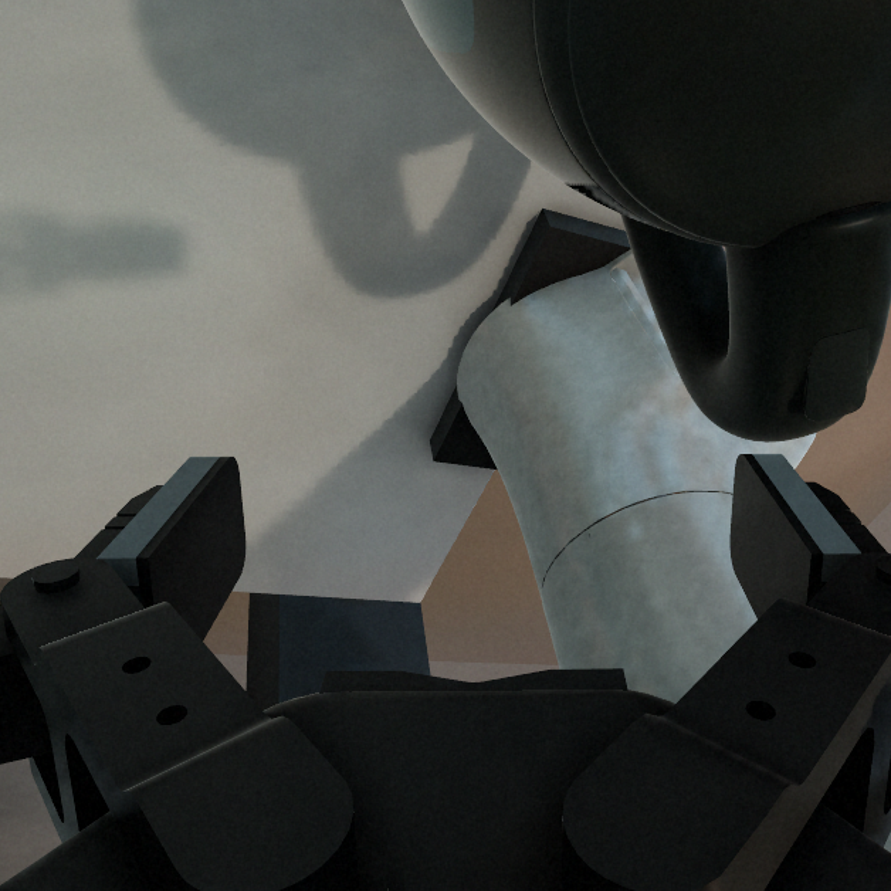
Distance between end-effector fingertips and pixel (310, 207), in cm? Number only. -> 28.1
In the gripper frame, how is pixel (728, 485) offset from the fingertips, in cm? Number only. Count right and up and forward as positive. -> (9.7, -8.8, 19.2)
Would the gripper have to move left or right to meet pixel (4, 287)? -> left
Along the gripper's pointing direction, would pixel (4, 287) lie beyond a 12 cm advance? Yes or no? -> yes
